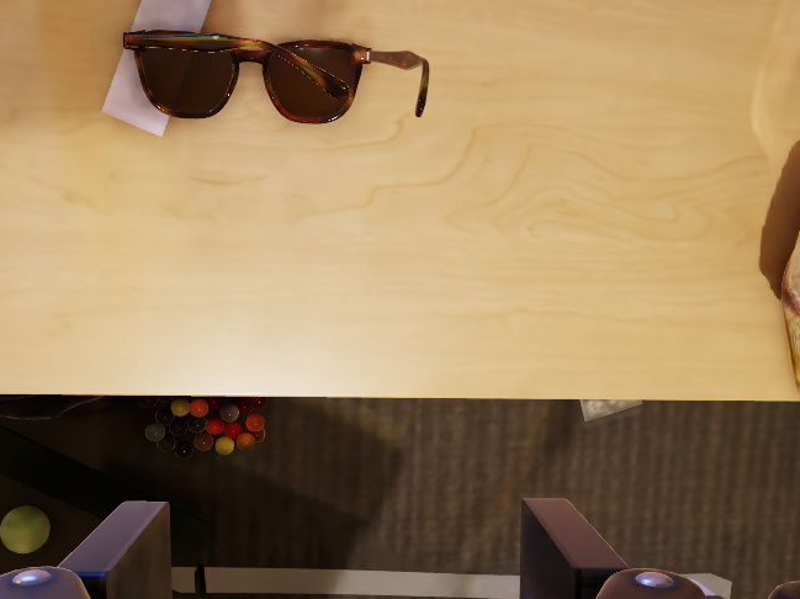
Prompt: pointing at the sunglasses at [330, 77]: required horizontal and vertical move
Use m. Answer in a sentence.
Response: The end effector points straight at the sunglasses at [330, 77] after shifting 0.012 m to the left and 0.148 m up.

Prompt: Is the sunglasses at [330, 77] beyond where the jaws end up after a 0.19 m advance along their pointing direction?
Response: yes

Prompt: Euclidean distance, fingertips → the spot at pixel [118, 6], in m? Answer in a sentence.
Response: The straight-line distance between the gripper tips and the spot at pixel [118, 6] is 0.409 m.

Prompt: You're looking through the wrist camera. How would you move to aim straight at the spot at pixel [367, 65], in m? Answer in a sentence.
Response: The sideways and vertical offset from the gripper's axis to the spot at pixel [367, 65] is 0.007 m to the right and 0.179 m up.

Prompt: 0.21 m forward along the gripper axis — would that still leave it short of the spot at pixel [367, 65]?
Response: yes

